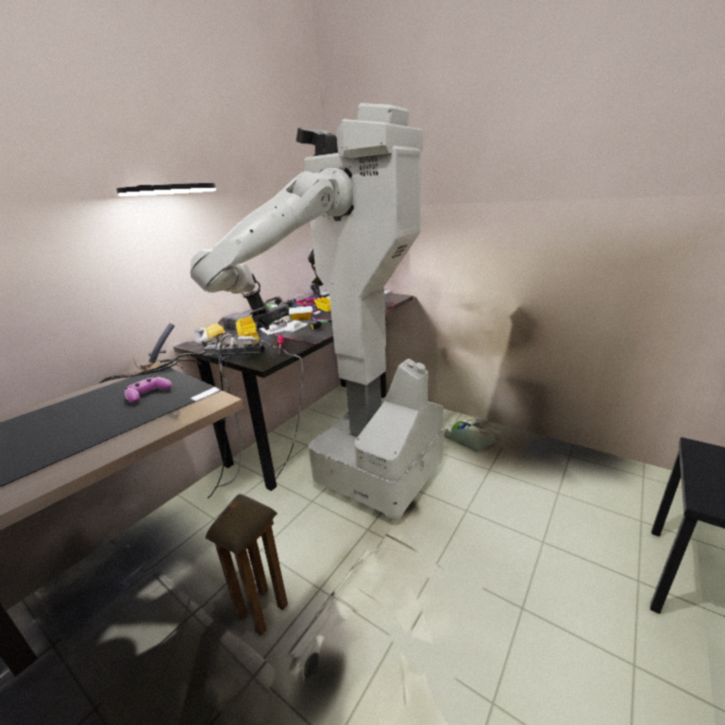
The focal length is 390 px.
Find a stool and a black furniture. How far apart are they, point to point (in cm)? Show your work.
Stool: at (243, 565), depth ~ 113.8 cm
Black furniture: at (703, 482), depth ~ 117.5 cm
Gap in the image plane ~ 141.3 cm
Depth gap = 117.5 - 113.8 = 3.7 cm
Total distance = sqrt(gap in the image plane**2 + depth gap**2) = sqrt(141.3**2 + 3.7**2) = 141.3 cm
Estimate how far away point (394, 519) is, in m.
1.687
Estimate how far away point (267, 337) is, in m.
1.772
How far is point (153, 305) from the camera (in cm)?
163.5
